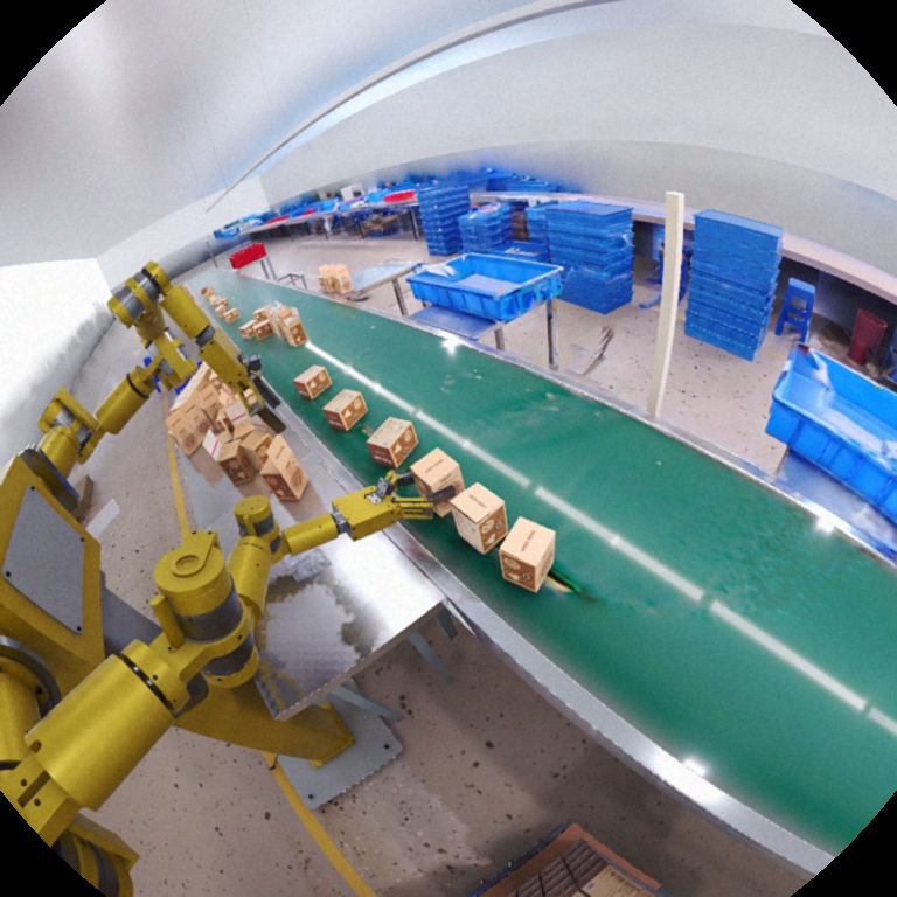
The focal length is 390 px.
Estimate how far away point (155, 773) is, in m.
0.917
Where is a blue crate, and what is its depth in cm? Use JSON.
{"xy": [453, 280], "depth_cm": 187.1}
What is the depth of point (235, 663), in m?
0.307
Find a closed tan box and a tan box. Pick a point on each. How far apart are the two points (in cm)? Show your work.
Closed tan box: pixel (398, 436), depth ≈ 94.1 cm
Tan box: pixel (485, 533), depth ≈ 69.9 cm
Gap across the image ≈ 26.4 cm
Depth gap = 94.1 - 69.9 = 24.2 cm
Straight-line distance = √(gap across the image² + depth gap²) = √(26.4² + 24.2²) = 35.8 cm
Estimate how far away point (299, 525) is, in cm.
62.3
